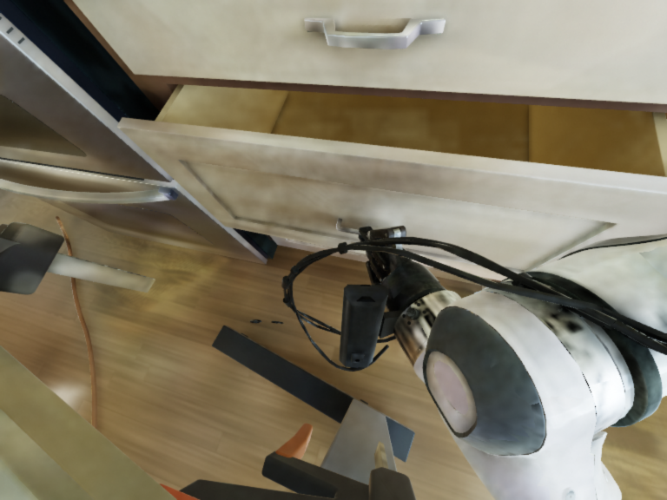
ok so the surface at (482,444) and the surface at (226,319), which one is further away from the camera in this shot
surface at (226,319)
Estimate depth: the surface at (642,153). Measure in cm.
28.2
please estimate depth for the surface at (611,344)
Measure in cm.
13.6
The surface at (38,309) and the surface at (642,153): distance (cm)?
182.7
Work out which of the surface at (409,256) and the surface at (38,309) is closer to the camera.
surface at (409,256)
Can you tell if the surface at (135,314) is more than 200 cm away from the camera?
No.
Determine the distance from the surface at (135,314) to the surface at (482,444). Measure in cm.
125.4
